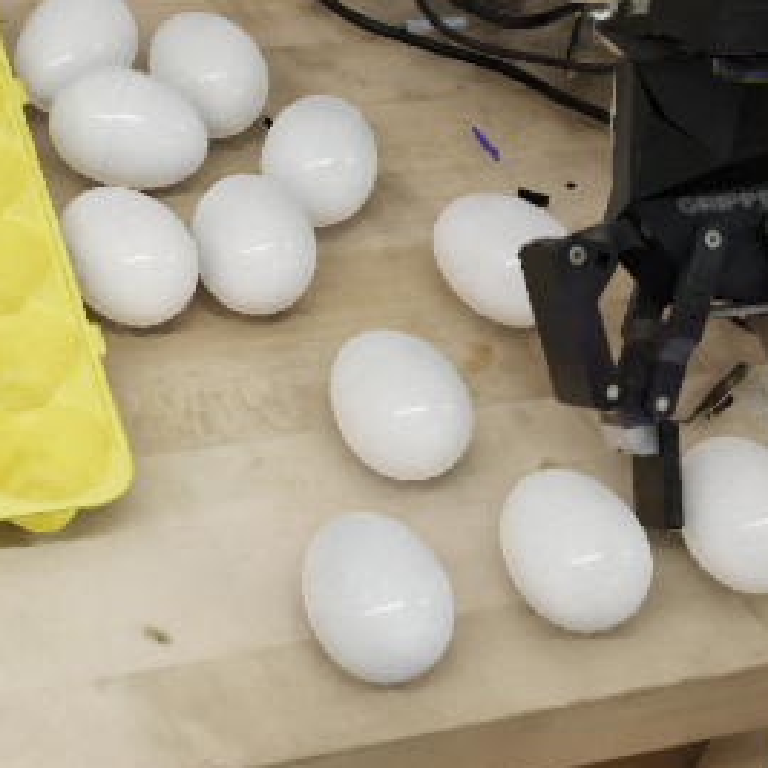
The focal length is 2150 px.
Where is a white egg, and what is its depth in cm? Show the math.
Pixel: (766, 513)
Endpoints: (750, 440), (750, 592)
Apparent size = 592 − 440 = 152 px
Actual size ≈ 5.3 cm
Distance = focal length × actual size ÷ apparent size = 2150 × 5.3 ÷ 152 = 75.0 cm
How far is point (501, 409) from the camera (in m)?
0.794
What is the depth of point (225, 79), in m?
0.849
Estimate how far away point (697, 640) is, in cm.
72.7
